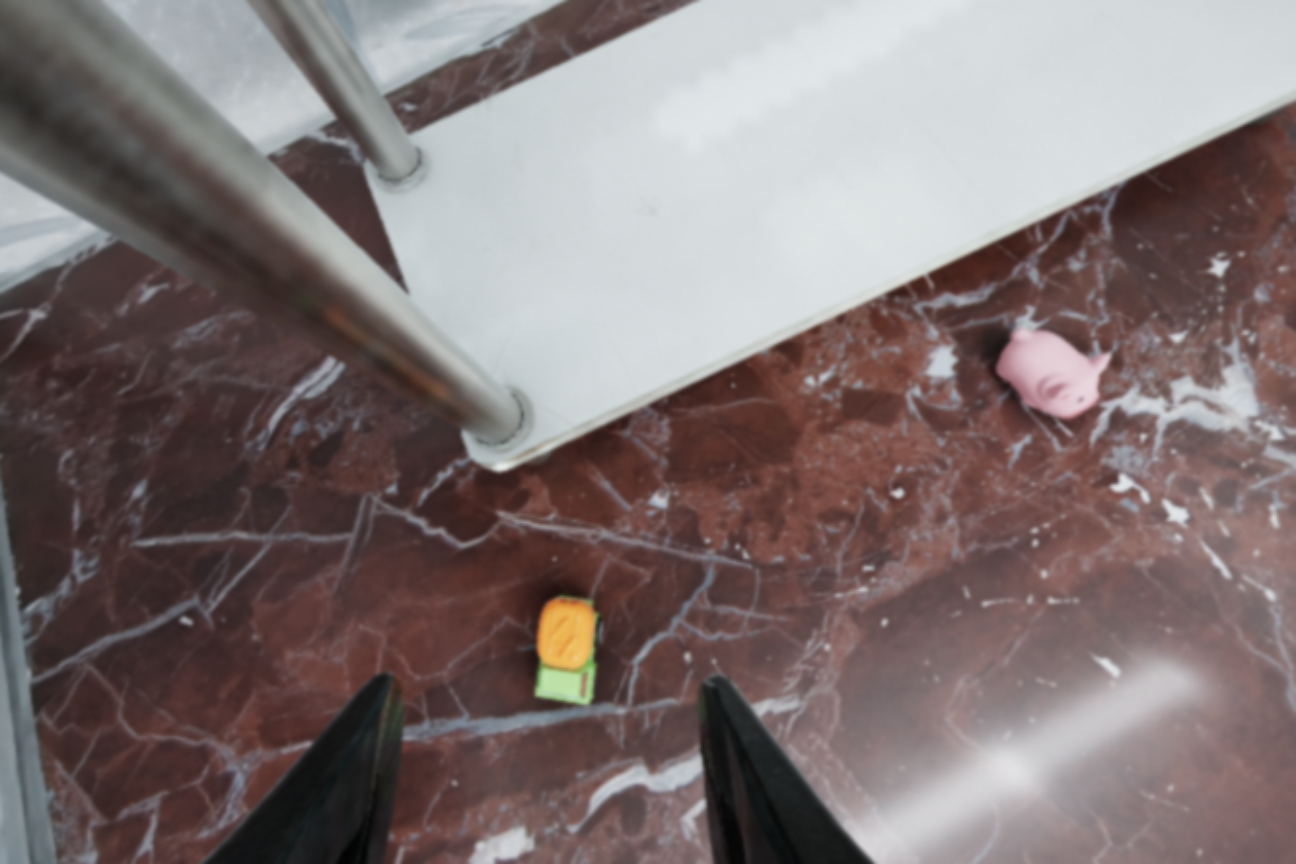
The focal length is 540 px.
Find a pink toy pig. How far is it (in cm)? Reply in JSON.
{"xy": [1065, 392], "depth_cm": 25.8}
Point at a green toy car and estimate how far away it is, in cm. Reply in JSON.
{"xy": [563, 635], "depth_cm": 25.0}
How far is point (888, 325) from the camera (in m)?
0.309
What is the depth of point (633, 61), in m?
0.302
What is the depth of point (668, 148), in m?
0.283
